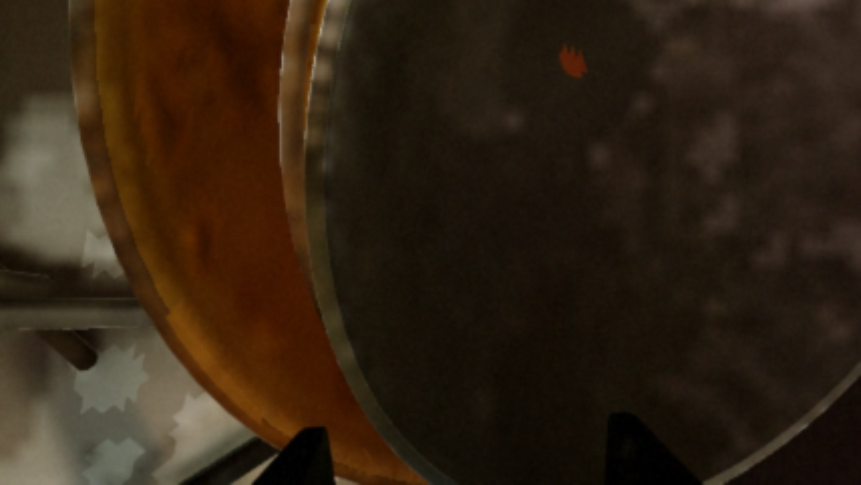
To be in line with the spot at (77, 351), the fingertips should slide 3 in to the left.
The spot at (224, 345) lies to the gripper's left.
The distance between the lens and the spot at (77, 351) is 8 in.
